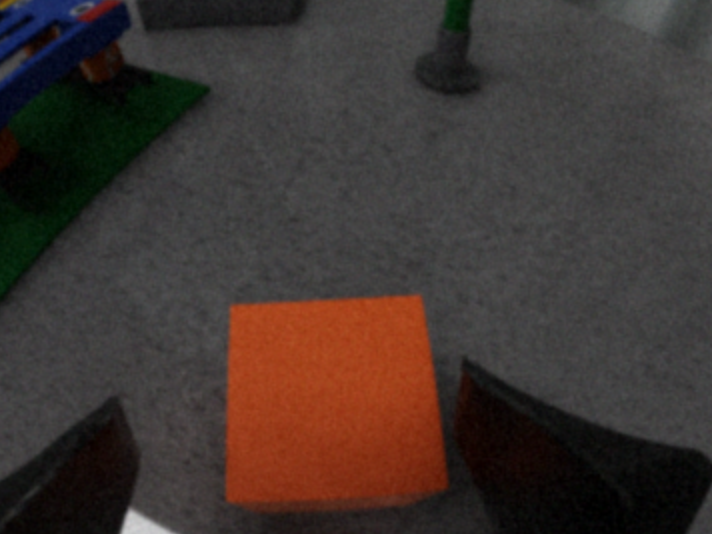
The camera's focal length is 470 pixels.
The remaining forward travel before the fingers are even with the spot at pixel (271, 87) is 22.1 cm.
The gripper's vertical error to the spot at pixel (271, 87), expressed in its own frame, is 8.7 cm up.
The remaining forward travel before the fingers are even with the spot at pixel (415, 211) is 12.8 cm.
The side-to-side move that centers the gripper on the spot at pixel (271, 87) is 1.0 cm to the left.
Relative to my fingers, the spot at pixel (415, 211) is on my right.
